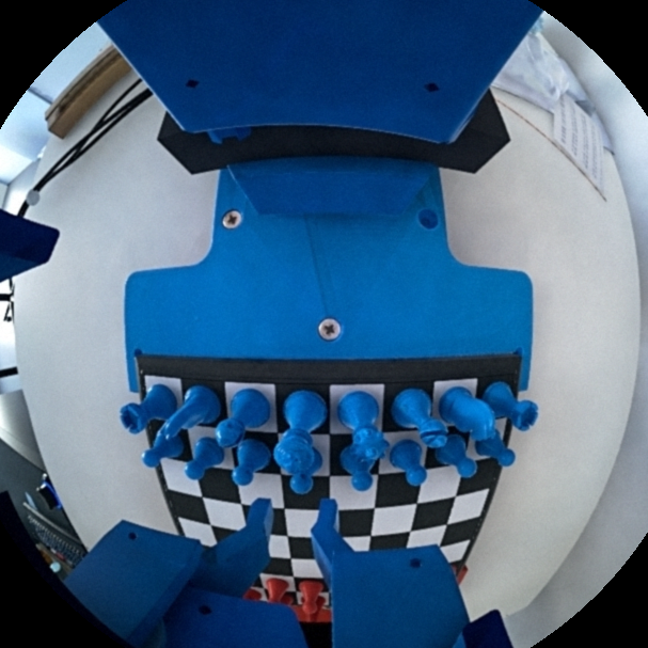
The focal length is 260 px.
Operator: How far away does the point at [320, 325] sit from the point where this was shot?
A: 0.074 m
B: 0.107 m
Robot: B
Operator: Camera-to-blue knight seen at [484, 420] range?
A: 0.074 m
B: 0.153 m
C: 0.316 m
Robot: A
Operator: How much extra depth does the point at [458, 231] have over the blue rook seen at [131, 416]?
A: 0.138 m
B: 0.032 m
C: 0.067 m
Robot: B
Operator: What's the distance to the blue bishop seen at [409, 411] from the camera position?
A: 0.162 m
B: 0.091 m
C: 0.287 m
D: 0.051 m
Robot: B
